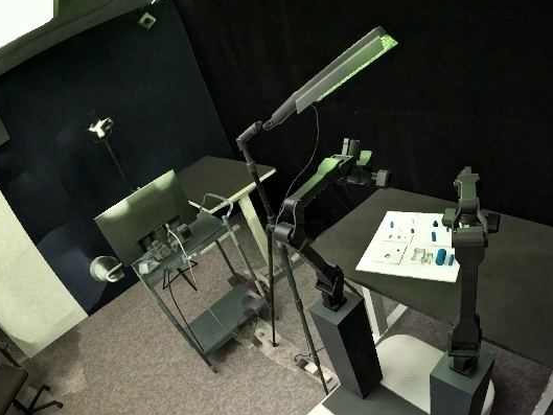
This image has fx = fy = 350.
> If I'm looking through this camera, how far away is the white task board at pixel (388, 248)?
[1] 2.7 feet
[2] 4.3 feet
[2]
> Which is the closer of the two, the screen at pixel (142, 213) or the cart at pixel (216, 330)?
[1] the cart
[2] the screen
[2]
> Point (549, 335) or point (517, 283), farther from camera?
[1] point (549, 335)
[2] point (517, 283)
[2]
